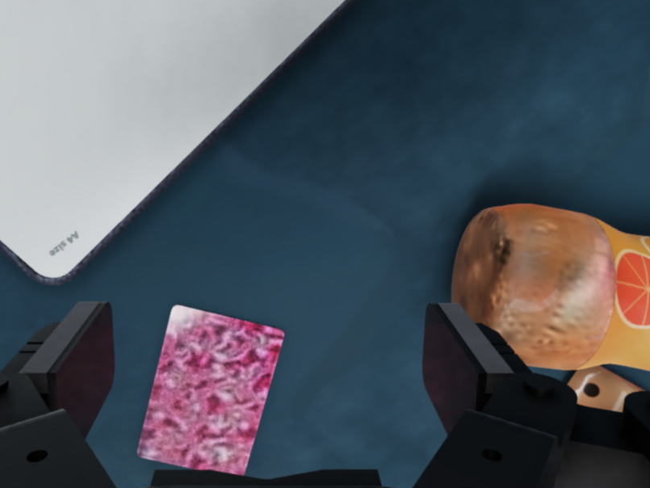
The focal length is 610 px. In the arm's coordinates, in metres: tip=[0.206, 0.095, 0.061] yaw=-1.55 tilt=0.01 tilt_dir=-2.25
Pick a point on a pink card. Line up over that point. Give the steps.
Pink card: pixel (223, 363)
Where the gripper would land: (269, 207)
Error right in the image ≈ -0.023 m
Error up in the image ≈ -0.078 m
Image right, in the arm's axes = (cos(yaw), sin(yaw)) = (cos(-1.55), sin(-1.55)) = (0.021, -1.000)
Image up, in the arm's axes = (-sin(yaw), cos(yaw)) = (1.000, 0.021)
Move = error right · image right + error up · image up = -0.023 · (0.021, -1.000) + (-0.078) · (1.000, 0.021) = (-0.078, 0.021) m
Goal = tip + move = (0.206, 0.095) + (-0.078, 0.021) = (0.128, 0.116) m
Distance to move = √((-0.078)² + 0.021²) = 0.081 m
Lined up to begin with (within 0.02 m)? 0.081 ≥ 0.02, so no
